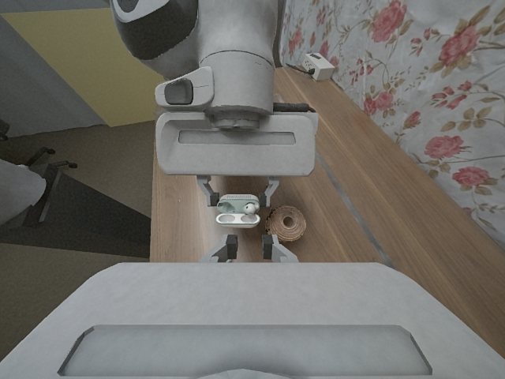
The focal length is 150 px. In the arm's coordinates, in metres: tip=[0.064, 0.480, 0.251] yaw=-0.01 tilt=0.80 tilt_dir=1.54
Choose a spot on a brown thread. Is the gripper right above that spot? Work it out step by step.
Brown thread: pixel (289, 222)
Where the gripper would land: (249, 254)
Offset right in the image: about 0.076 m
Offset up in the image: about 0.053 m
Image right, in the arm's axes = (cos(yaw), sin(yaw)) = (cos(-0.01), sin(-0.01)) = (1.000, -0.010)
Image up, in the arm's axes = (-sin(yaw), cos(yaw)) = (0.010, 1.000)
Move = offset right * image right + offset up * image up = 0.076 * (1.000, -0.010) + 0.053 * (0.010, 1.000) = (0.077, 0.052) m
New position = tip + move = (0.064, 0.480) + (0.077, 0.052) = (0.141, 0.532) m
Distance to move = sqrt(0.077^2 + 0.052^2) = 0.093 m
Lined up (within 0.02 m)? 0.093 >= 0.02, so no
